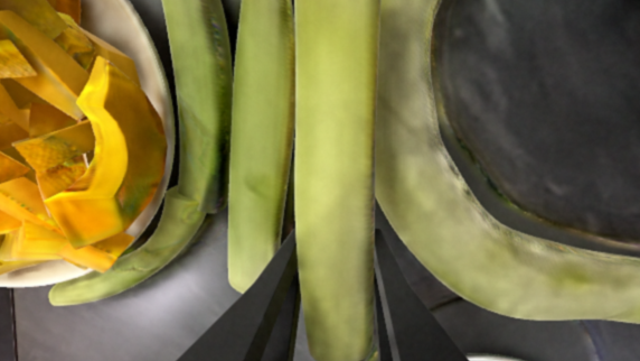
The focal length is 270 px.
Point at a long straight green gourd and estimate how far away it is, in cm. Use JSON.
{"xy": [345, 30], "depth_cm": 8.2}
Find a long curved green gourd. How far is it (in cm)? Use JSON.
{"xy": [608, 290], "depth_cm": 16.3}
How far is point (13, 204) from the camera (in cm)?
12.6
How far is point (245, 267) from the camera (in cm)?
16.9
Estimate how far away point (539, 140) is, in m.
0.18
